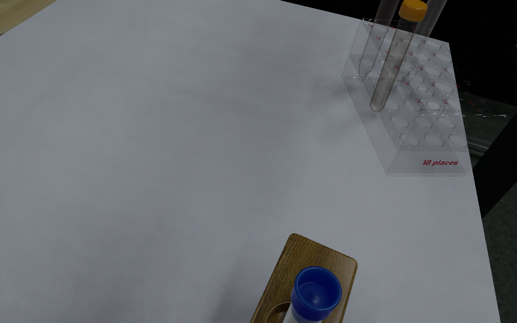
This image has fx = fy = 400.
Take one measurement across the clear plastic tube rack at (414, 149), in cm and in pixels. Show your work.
True size ≈ 17.6 cm
Edges: (354, 37), (469, 170)
Size in the image = √((469 - 354)² + (170 - 37)²) = 176 px
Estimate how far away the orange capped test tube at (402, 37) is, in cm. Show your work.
True size ≈ 3.4 cm
Edges: (396, 57), (409, 20)
Size in the image = √((409 - 396)² + (57 - 20)²) = 39 px
Distance from the camera = focal length × true size / size in the image = 400 × 3.4 / 39 = 34.9 cm
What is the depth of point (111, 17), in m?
0.476
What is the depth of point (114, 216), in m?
0.286
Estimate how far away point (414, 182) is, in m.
0.353
